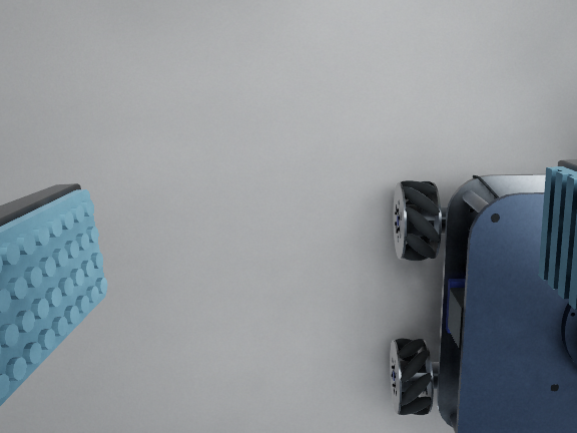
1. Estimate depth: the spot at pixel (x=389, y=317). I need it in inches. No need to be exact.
41 inches
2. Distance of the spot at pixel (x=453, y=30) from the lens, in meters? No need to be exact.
0.88 meters
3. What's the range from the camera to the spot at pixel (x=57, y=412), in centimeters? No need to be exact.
114 centimeters
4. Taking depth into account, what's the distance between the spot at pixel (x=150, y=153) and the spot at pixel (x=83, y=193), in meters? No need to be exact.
0.91 meters
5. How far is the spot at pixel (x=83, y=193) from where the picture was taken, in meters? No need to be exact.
0.10 meters
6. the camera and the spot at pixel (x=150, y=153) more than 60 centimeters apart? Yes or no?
yes
